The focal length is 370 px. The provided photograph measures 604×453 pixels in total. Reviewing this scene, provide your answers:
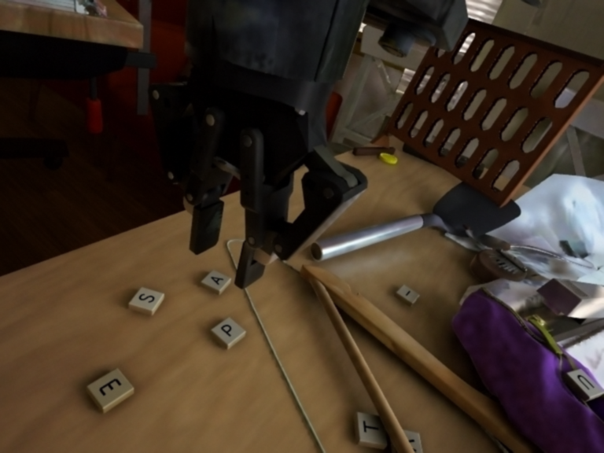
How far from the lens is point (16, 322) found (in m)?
0.24

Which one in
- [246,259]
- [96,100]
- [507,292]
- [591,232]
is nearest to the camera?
[246,259]

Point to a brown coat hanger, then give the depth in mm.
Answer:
[375,322], 303 mm

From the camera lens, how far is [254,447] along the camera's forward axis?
0.710 ft

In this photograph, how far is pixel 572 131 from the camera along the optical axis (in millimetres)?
1162

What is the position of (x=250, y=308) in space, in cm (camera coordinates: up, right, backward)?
(-6.8, -4.3, -30.4)

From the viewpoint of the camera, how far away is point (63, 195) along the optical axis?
5.050ft

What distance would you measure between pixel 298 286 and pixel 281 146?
18.9cm

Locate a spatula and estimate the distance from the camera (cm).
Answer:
[451,205], 53.2 cm

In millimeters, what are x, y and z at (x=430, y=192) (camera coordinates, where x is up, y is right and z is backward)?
(57, 215, -611)

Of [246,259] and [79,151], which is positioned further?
[79,151]

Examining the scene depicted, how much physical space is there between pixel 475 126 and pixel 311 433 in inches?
19.39

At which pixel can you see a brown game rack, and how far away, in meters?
[462,68], 0.562 meters

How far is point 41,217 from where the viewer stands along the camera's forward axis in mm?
1398

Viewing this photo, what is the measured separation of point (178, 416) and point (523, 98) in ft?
1.81

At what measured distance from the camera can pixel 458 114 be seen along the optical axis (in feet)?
1.85

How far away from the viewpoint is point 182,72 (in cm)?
166.0

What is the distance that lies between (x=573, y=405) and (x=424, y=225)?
247mm

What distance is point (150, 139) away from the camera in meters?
1.38

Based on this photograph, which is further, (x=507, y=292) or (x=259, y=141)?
(x=507, y=292)

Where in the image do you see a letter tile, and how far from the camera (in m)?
[228,333], 0.270 m
